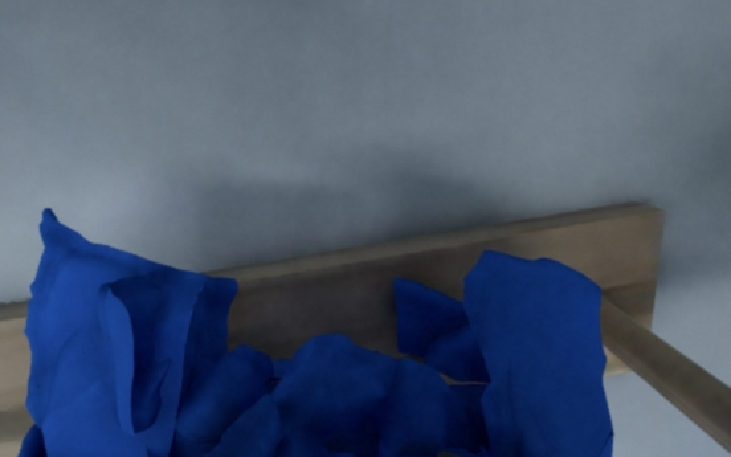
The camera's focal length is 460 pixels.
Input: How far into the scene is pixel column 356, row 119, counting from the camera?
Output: 18.2 centimeters.
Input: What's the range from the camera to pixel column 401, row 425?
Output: 12.4 centimeters.
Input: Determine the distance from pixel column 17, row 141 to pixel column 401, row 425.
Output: 16.3 centimeters.
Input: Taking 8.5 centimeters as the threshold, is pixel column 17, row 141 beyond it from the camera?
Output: Yes.
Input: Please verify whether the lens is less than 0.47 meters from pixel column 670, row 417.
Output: Yes.
